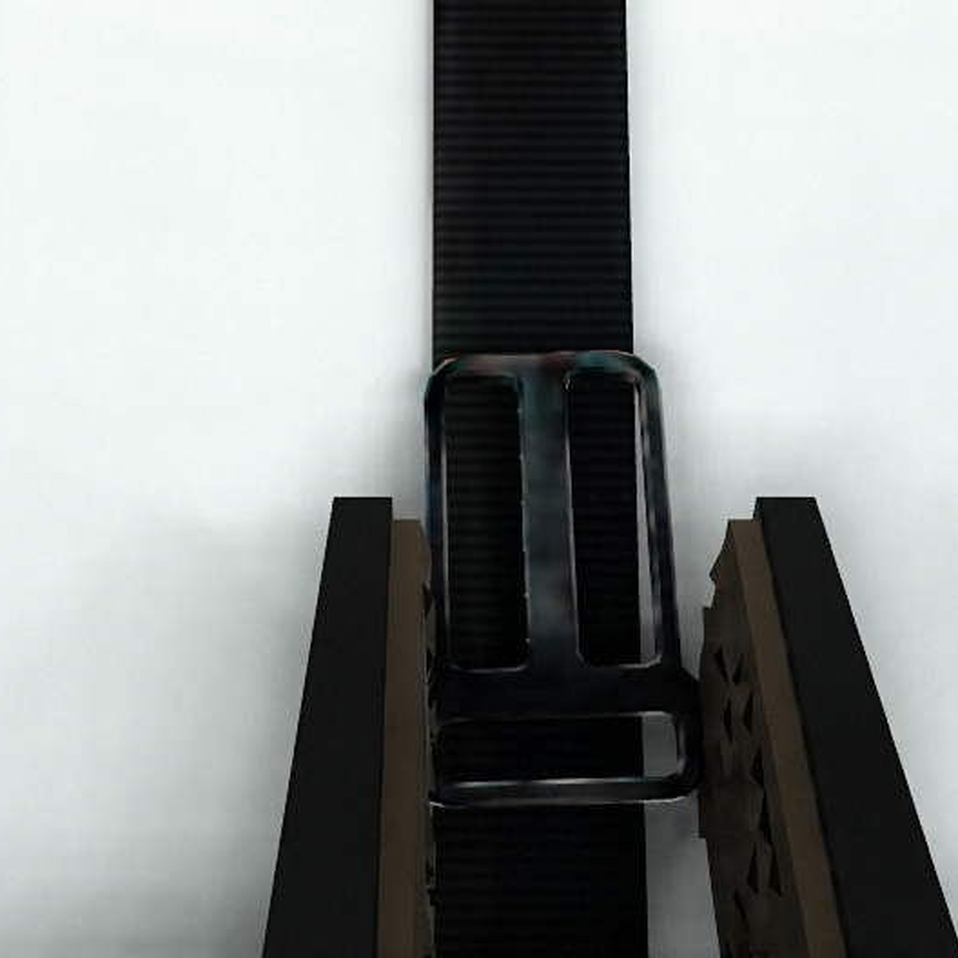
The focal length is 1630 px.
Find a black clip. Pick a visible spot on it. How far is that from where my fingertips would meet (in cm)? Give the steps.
Where the fingertips would meet: pixel (565, 628), depth ≈ 12.2 cm
Black clip: pixel (605, 692), depth ≈ 12.3 cm
Forward = object depth - fingertip depth = 12.3 - 12.2 = 0.1 cm
Right of the fingertips ≈ 0.3 cm
Down from the fingertips ≈ 0.5 cm
Straight-line distance = √(forward² + right² + down²) = √(0.1² + 0.3² + 0.5²) = 0.6 cm
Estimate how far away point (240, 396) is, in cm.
13.8
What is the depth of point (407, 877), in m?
0.092
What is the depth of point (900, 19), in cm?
14.6
